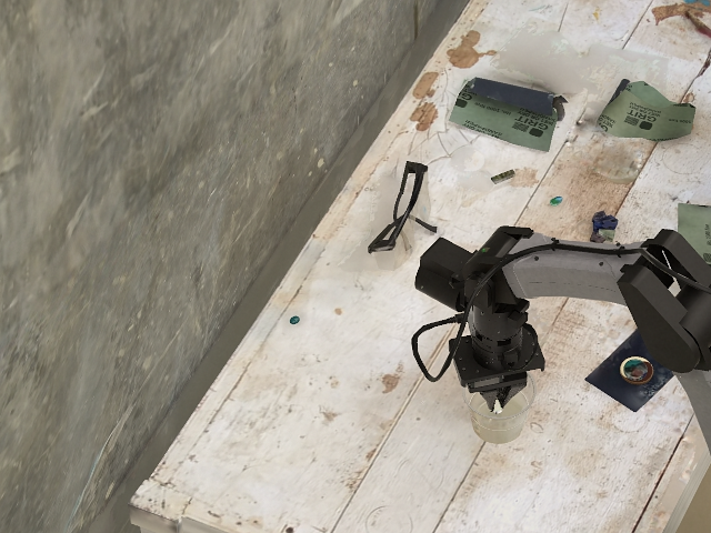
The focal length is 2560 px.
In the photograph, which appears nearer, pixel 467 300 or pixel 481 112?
pixel 467 300

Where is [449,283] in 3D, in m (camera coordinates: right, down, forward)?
(0.107, 0.020, 2.920)

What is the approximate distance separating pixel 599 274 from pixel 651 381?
0.43 meters

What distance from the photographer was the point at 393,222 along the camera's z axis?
3.25m

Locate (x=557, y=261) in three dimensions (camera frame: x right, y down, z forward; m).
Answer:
(0.219, -0.005, 2.769)

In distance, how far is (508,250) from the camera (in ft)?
9.33

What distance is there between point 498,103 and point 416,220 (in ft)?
0.84

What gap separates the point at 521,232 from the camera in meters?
2.85

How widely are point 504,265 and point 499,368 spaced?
0.628ft

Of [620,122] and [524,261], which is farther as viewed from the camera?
[620,122]

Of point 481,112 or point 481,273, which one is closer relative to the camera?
point 481,273

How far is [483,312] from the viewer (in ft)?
9.50

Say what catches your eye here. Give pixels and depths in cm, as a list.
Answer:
- curled green sandpaper (623, 108): 341.0 cm
- glasses (404, 224): 323.8 cm
- folded green sandpaper (523, 124): 341.0 cm

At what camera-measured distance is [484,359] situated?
2.96m

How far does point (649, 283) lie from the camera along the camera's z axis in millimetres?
2671

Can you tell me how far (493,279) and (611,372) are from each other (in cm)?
36.0

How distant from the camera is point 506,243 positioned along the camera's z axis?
2.85m

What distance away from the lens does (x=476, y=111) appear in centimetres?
342.7
